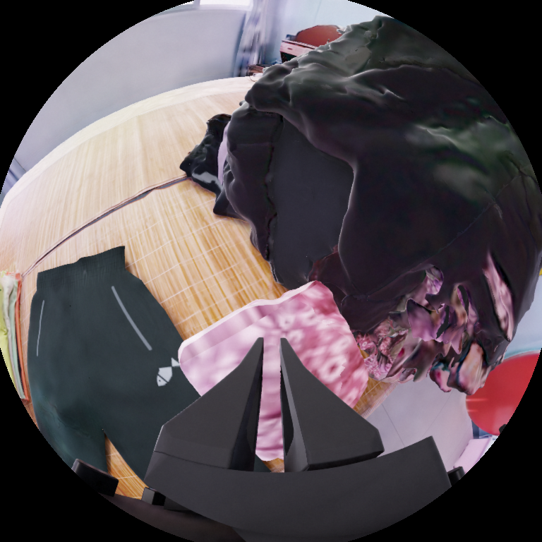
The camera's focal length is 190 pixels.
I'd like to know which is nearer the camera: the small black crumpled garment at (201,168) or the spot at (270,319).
the spot at (270,319)

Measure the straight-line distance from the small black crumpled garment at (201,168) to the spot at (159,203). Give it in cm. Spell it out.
thirteen centimetres

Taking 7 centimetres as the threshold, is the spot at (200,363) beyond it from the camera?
yes

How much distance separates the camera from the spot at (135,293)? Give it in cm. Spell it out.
twenty-nine centimetres

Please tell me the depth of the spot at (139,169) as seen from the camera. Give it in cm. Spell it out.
forty centimetres

